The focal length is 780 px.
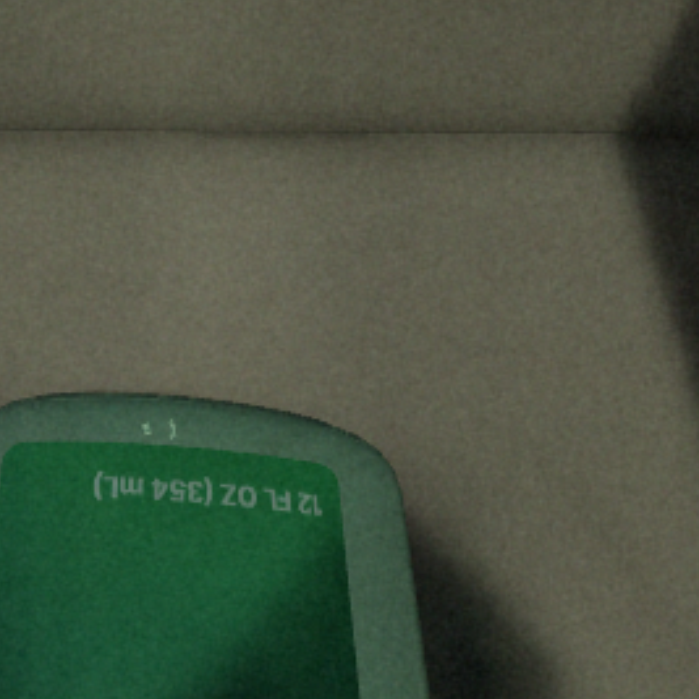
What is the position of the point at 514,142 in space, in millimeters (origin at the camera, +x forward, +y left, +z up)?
(253, -44, 57)

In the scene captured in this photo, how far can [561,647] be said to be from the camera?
16.9 cm

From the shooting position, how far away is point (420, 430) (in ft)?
0.633

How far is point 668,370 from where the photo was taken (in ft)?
0.706

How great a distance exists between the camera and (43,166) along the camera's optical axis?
0.220 m

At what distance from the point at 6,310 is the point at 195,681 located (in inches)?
5.31

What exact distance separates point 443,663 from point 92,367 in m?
0.106

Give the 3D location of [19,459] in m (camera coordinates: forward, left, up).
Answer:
(0.098, 0.044, -0.015)

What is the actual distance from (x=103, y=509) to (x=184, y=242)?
12.7 cm

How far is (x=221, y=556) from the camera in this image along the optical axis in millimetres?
98

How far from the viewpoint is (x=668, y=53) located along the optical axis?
0.239 m

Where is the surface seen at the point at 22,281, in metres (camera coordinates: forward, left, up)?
(0.197, 0.086, 0.018)

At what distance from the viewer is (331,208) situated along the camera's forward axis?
22.8cm

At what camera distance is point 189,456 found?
0.343ft

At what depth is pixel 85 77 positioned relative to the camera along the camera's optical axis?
0.215 meters
